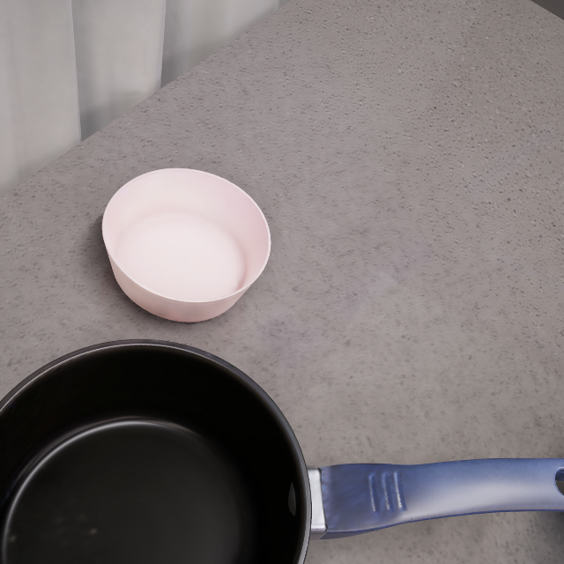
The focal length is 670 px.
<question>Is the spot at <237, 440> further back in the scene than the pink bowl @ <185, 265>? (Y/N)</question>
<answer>N</answer>
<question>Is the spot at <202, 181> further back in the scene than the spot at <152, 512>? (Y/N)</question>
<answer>Y</answer>
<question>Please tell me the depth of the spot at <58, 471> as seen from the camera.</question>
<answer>402 millimeters</answer>
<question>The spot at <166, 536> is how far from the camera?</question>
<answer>397 millimeters</answer>
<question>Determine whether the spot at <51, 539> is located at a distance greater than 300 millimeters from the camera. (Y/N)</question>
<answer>Y</answer>
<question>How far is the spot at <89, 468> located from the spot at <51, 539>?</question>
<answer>45 millimeters</answer>
